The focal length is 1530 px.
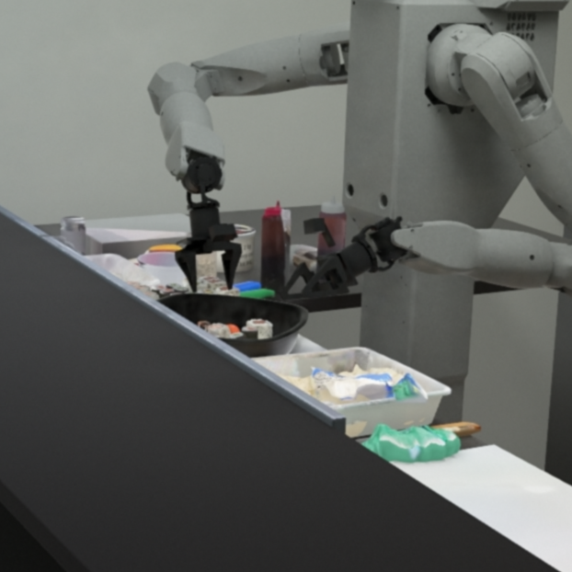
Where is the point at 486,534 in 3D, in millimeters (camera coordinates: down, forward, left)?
(220, 1350, -177)

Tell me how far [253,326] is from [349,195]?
0.390 metres

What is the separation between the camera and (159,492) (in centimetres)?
142.1

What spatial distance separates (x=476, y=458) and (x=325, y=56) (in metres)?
1.103

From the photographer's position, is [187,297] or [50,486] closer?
[50,486]

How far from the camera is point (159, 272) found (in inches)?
132.56

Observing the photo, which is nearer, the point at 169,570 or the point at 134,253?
the point at 169,570

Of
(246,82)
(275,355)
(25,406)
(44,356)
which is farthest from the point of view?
(246,82)

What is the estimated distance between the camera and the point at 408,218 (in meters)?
2.962

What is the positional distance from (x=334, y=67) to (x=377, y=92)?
10.69 inches

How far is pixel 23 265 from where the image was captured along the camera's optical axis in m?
2.284

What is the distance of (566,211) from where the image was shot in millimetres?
2890

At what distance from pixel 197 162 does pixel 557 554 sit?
3.741 feet

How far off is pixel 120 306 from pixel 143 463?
60.2 cm

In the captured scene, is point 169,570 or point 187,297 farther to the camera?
point 187,297

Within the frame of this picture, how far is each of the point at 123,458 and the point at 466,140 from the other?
1.639 meters

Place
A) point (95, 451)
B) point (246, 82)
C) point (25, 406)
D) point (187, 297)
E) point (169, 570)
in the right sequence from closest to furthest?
1. point (169, 570)
2. point (95, 451)
3. point (25, 406)
4. point (187, 297)
5. point (246, 82)

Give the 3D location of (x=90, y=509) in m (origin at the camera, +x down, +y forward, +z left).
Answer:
(0.201, 1.376, 0.176)

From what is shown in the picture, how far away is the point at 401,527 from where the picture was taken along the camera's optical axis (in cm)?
136.0

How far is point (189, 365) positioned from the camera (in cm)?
181.6

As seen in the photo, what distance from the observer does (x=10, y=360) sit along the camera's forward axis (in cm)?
180.9

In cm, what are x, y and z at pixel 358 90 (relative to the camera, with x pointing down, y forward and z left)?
(-38.5, 300.1, -14.2)

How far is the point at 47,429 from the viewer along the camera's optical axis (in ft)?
5.185
